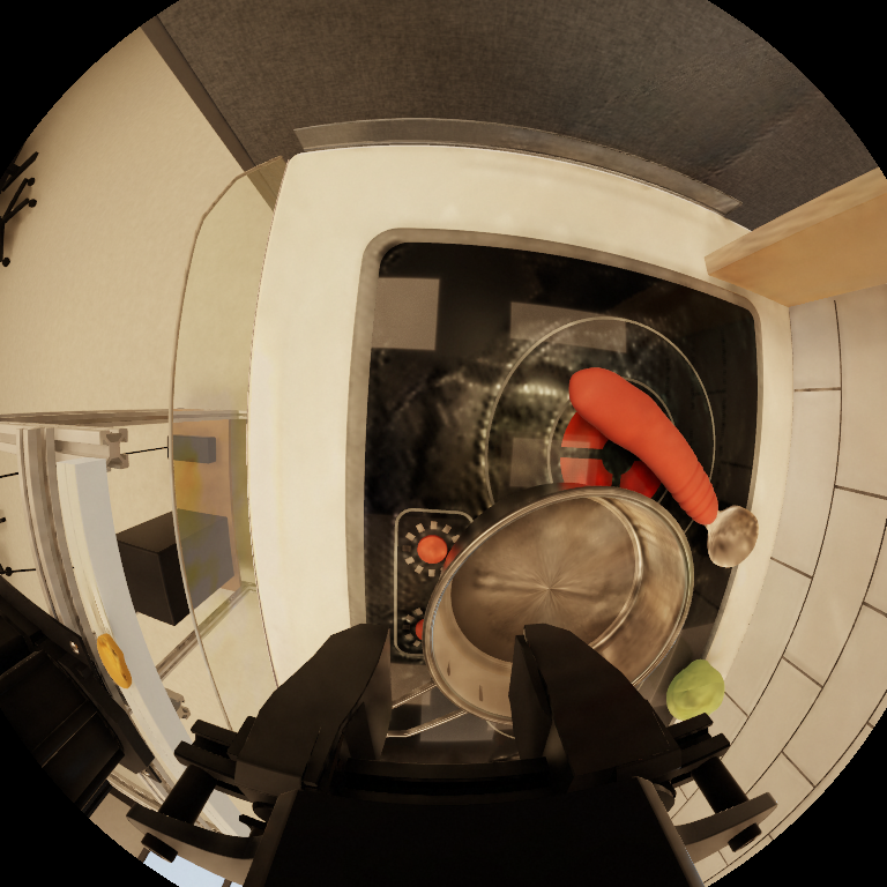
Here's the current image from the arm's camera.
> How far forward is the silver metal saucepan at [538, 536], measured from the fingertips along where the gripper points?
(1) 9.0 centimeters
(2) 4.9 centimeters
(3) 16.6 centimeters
2
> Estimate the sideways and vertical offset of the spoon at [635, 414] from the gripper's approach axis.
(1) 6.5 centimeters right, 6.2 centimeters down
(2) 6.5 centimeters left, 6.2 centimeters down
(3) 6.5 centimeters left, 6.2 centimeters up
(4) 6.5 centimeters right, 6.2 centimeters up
4
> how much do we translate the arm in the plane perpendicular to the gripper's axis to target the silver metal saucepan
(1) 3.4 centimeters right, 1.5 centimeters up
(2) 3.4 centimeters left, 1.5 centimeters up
1
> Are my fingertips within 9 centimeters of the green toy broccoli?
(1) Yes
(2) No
2
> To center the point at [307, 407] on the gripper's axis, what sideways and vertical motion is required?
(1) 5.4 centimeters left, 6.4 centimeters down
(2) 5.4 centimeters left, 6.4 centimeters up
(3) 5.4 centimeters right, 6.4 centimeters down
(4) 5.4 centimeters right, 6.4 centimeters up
2
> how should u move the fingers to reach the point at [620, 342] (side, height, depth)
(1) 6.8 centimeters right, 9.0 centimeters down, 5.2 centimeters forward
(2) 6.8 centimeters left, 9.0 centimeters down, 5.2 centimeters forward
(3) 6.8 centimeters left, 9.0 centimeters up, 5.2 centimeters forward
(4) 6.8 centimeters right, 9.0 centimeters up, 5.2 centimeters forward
4
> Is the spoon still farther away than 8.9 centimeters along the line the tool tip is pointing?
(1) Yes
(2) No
2
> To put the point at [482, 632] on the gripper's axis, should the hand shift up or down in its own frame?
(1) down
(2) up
1
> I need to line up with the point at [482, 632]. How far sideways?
1.4 centimeters right
